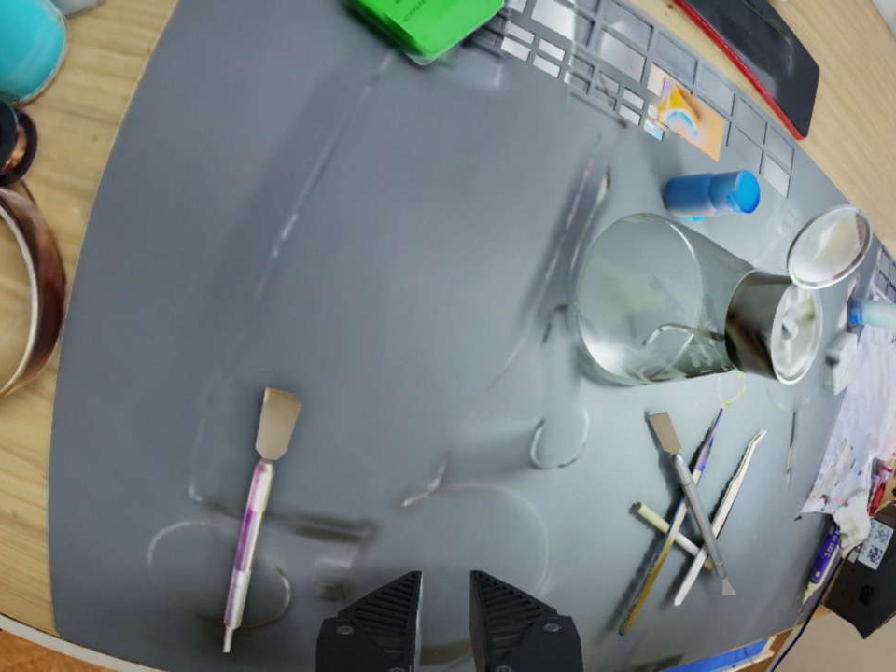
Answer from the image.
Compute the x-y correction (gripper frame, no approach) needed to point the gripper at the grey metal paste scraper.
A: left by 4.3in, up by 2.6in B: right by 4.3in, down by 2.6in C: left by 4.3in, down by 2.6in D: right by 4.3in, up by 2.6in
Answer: D
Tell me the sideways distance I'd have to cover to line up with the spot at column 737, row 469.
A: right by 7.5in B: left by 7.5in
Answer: A
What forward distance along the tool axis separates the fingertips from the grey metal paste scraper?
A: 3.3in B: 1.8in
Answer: B
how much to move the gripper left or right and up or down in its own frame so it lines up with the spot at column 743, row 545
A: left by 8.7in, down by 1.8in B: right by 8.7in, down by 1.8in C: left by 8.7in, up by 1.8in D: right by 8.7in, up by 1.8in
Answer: B
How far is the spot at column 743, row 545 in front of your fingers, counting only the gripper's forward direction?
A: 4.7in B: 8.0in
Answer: A
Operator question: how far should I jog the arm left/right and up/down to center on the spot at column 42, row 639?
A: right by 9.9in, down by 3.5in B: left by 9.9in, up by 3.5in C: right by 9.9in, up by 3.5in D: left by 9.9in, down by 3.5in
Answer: D
